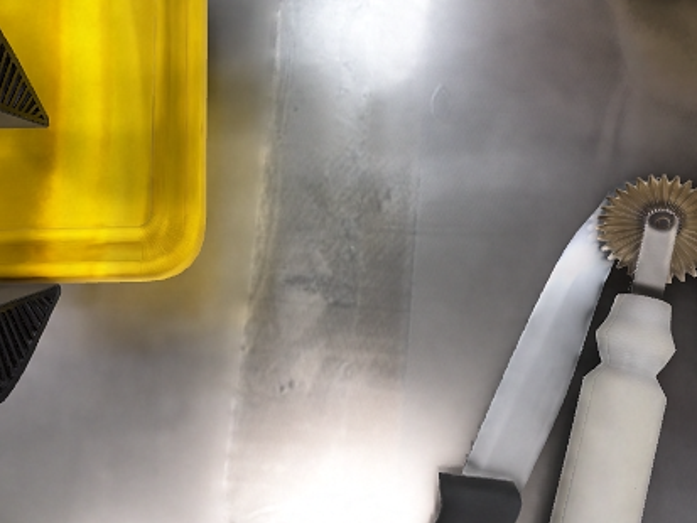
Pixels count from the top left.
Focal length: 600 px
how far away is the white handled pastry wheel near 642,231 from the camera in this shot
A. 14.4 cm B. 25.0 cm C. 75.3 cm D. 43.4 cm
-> B
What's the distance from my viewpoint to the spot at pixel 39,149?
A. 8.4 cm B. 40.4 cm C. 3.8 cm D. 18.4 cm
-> D
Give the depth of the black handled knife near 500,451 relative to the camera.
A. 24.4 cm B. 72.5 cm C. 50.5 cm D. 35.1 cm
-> A
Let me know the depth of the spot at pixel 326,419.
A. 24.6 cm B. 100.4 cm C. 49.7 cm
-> A
